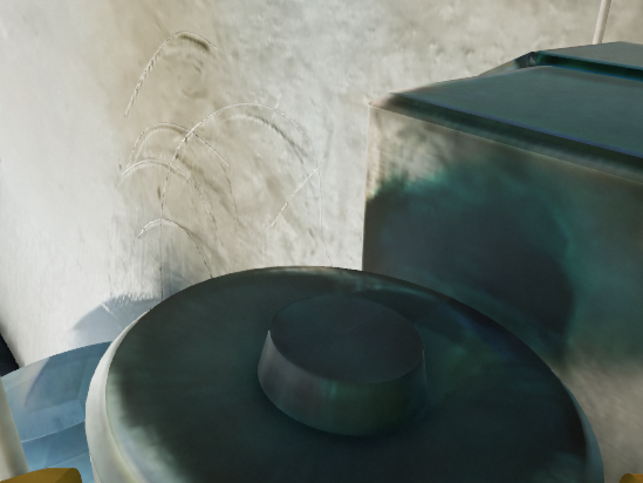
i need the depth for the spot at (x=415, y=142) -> About 6.5 inches.
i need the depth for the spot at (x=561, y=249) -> About 5.5 inches.
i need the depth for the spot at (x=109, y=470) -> About 3.3 inches.
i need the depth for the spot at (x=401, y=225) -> About 7.1 inches.
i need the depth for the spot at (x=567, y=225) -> About 5.4 inches.
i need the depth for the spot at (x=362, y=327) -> About 3.9 inches.
